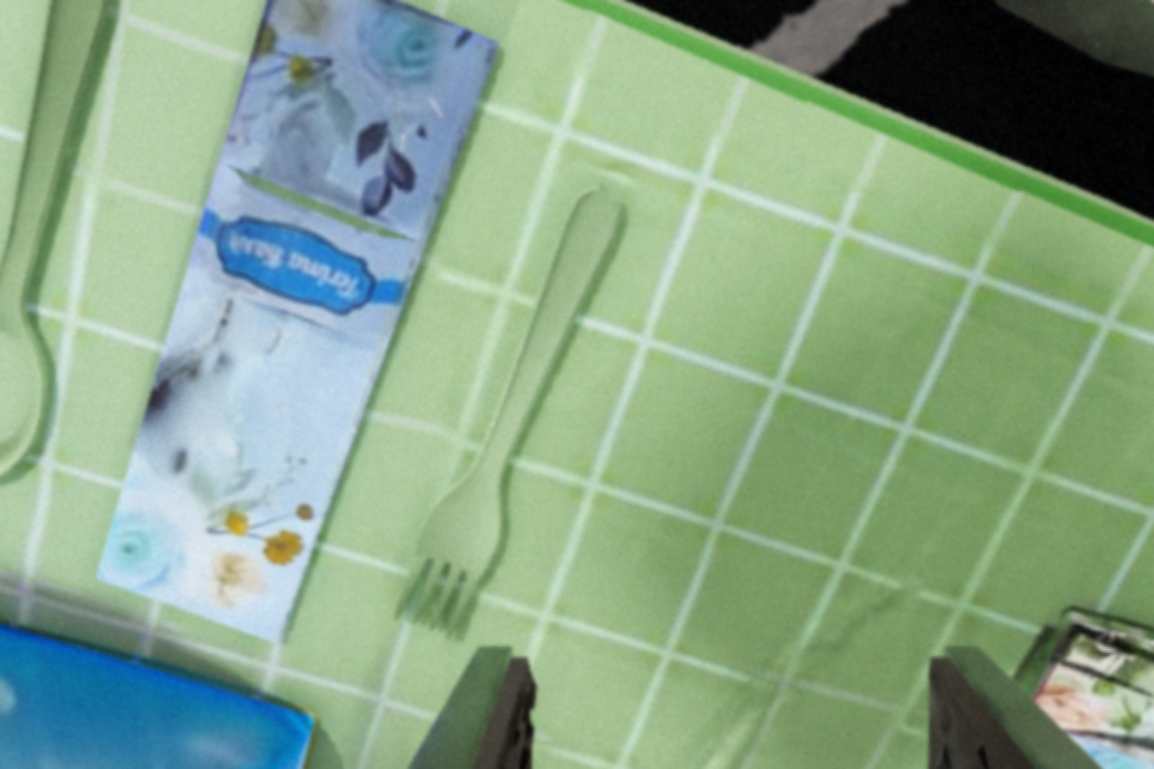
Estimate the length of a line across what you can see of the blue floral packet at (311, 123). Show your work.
Real span ≈ 6.3 cm
Edge pixels: (228, 95), (455, 172)
Span in pixels = sqrt((455 - 228)^2 + (172 - 95)^2) = 240 px
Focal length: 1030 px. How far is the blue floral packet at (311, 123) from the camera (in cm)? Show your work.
Depth = focal length * real span / span in pixels = 1030 * 6.3 / 240 = 27.0 cm
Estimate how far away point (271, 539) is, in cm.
32.0
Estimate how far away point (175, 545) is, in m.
0.321
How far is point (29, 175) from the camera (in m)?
0.287
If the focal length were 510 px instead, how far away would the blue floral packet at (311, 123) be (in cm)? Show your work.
Depth = focal length * real span / span in pixels = 510 * 6.3 / 240 = 13.4 cm
